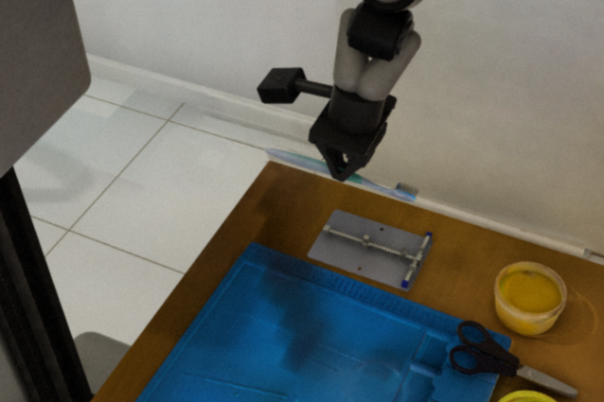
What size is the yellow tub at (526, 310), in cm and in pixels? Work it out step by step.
Actual size ≈ 7.5 cm
Endpoints: (530, 262), (530, 334)
Apparent size = 334 − 262 = 72 px
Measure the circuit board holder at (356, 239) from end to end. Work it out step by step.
Actual size ≈ 11.9 cm
Endpoints: (322, 229), (423, 263)
Apparent size = √((423 − 322)² + (263 − 229)²) = 107 px
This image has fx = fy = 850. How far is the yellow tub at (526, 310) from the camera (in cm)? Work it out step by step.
Depth = focal length × actual size / apparent size = 850 × 7.5 / 72 = 88.5 cm
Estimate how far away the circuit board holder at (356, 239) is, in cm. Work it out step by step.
Depth = focal length × actual size / apparent size = 850 × 11.9 / 107 = 94.5 cm
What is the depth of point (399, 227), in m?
0.982
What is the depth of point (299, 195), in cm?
102.7
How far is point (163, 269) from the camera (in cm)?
190.0
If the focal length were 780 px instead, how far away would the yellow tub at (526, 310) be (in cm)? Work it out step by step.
Depth = focal length × actual size / apparent size = 780 × 7.5 / 72 = 81.2 cm
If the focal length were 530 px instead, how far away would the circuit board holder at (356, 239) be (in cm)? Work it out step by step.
Depth = focal length × actual size / apparent size = 530 × 11.9 / 107 = 58.9 cm
